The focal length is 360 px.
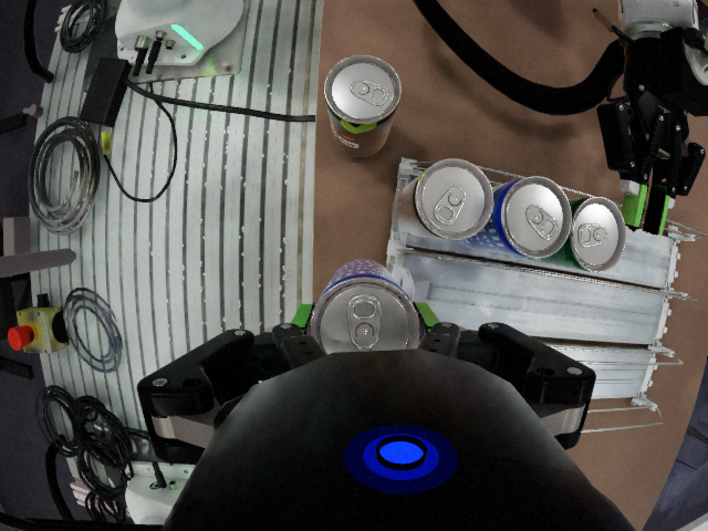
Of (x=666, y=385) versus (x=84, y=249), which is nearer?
(x=666, y=385)

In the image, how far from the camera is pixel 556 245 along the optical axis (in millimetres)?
210

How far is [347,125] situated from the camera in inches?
9.31

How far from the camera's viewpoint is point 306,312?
0.565 feet

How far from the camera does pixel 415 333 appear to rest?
16.7 cm

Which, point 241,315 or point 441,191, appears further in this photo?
point 241,315

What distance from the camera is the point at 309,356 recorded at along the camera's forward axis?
0.345ft

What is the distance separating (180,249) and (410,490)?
529 mm

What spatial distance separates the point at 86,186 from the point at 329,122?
421mm

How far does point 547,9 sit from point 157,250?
0.63 metres

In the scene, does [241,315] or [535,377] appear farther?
[241,315]

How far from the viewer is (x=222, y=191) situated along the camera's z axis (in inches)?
18.95

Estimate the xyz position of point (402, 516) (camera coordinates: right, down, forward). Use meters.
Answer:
(0.004, 0.019, 0.023)

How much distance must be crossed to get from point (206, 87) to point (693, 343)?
0.83 meters

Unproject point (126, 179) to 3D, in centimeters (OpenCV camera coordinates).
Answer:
(-35.3, -13.3, 47.5)

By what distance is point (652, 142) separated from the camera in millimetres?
220

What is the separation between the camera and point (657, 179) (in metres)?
0.25

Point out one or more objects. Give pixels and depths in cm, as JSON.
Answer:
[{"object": "blue beverage can", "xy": [541, 210], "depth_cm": 20.7}]
